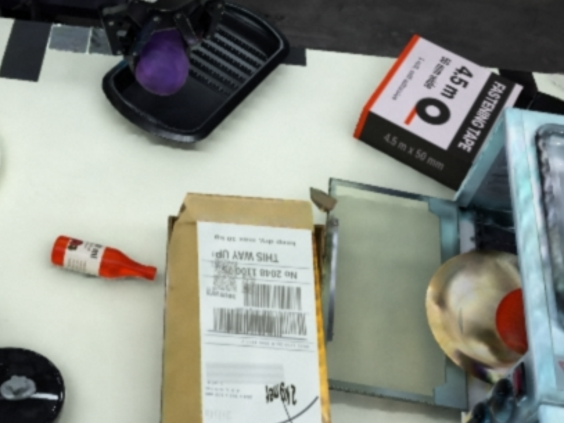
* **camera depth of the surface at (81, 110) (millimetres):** 988
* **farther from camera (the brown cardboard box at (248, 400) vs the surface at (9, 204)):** surface at (9, 204)
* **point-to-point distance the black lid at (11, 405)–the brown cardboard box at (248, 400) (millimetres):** 224
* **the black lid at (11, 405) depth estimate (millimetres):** 737
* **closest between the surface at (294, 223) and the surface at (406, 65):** surface at (294, 223)
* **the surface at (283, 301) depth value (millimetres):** 751
